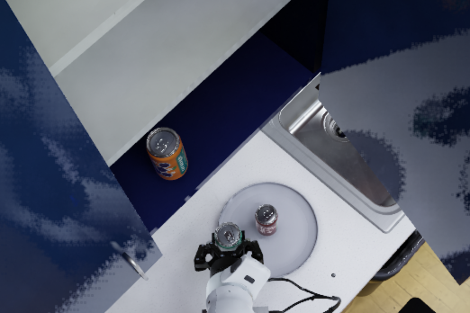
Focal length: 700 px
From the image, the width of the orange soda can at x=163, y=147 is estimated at 0.06 m.
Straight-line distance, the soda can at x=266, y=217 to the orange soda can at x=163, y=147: 0.67 m.
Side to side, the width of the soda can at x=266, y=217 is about 0.06 m.
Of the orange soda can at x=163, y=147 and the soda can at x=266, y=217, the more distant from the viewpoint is the soda can.
